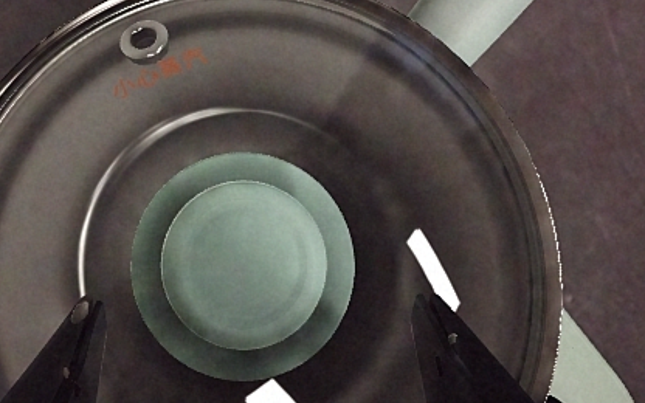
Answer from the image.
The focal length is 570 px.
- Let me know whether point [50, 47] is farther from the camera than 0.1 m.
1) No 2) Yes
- 2) Yes
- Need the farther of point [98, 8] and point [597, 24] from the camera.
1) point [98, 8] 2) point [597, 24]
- 2) point [597, 24]
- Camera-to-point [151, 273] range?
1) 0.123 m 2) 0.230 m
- 1) 0.123 m
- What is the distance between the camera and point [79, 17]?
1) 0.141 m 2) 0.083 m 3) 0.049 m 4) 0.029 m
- 1) 0.141 m
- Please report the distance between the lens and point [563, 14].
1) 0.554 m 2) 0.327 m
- 2) 0.327 m
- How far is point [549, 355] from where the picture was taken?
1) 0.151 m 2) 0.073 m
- 1) 0.151 m
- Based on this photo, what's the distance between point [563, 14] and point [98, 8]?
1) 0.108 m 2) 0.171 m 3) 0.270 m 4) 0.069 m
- 3) 0.270 m
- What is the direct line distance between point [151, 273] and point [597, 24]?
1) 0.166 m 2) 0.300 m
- 2) 0.300 m
